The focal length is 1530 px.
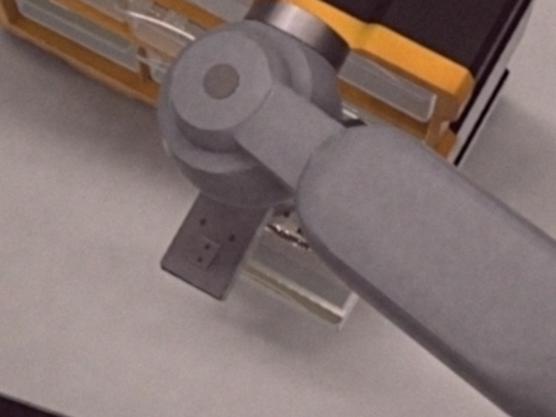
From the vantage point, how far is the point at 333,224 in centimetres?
71.2

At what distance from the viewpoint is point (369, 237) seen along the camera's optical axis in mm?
704

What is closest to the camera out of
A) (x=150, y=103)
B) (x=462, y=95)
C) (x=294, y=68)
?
(x=294, y=68)

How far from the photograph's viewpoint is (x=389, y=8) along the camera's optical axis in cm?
93.6

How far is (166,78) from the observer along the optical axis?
31.14 inches

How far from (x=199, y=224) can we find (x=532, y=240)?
0.751ft

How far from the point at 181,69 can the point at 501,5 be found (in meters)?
0.257

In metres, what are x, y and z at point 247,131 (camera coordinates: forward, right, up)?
(0.747, -0.015, 0.037)

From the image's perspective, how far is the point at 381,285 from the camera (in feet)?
2.288

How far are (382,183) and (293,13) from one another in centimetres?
11.9

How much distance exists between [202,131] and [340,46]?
0.090 meters

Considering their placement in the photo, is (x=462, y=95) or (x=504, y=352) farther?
(x=462, y=95)

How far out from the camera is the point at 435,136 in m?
0.989

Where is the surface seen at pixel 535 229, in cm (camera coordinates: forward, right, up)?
(68.6, 11.6, -0.9)

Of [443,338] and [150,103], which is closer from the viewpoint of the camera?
[443,338]

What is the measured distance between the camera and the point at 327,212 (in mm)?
715

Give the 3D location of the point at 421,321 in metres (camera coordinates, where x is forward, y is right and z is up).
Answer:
(0.686, 0.065, -0.051)

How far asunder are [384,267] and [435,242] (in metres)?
0.026

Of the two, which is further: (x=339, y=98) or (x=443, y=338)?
(x=339, y=98)

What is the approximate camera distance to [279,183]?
773mm

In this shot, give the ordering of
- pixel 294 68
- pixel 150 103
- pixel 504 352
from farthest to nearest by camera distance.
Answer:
pixel 150 103, pixel 294 68, pixel 504 352

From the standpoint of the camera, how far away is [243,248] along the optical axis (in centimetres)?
84.2

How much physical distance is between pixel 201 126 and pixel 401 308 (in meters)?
0.141
